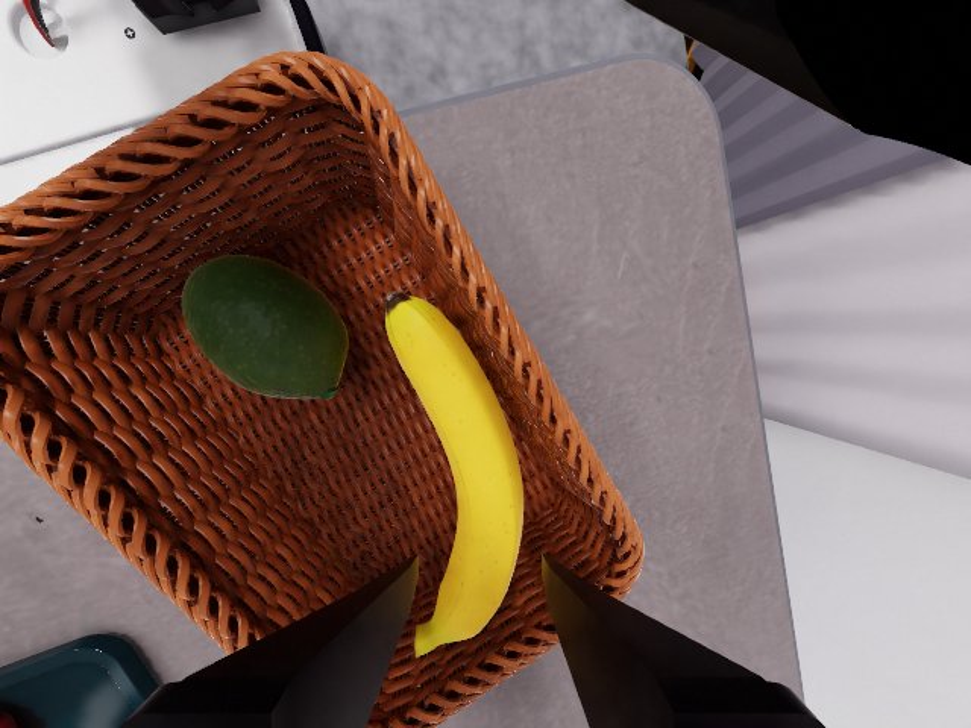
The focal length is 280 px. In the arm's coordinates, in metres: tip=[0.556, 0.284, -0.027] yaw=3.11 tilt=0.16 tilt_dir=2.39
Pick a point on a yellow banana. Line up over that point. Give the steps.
Yellow banana: pixel (457, 387)
Going straight down, the gripper lands at: (475, 520)
Offset right in the picture ~ -0.008 m
Offset up in the picture ~ 0.075 m
Picture right, in the arm's axes = (cos(yaw), sin(yaw)) = (cos(3.11), sin(3.11)) = (-1.000, 0.032)
Picture up, in the arm's axes = (-sin(yaw), cos(yaw)) = (-0.032, -1.000)
Move = offset right * picture right + offset up * picture up = -0.008 * (-1.000, 0.032) + 0.075 * (-0.032, -1.000) = (0.006, -0.075) m
New position = tip + move = (0.556, 0.284) + (0.006, -0.075) = (0.562, 0.209) m
Length of the move = sqrt(0.006**2 + (-0.075)**2) = 0.075 m
Lined up to begin with (within 0.02 m)? 0.075 >= 0.02, so no
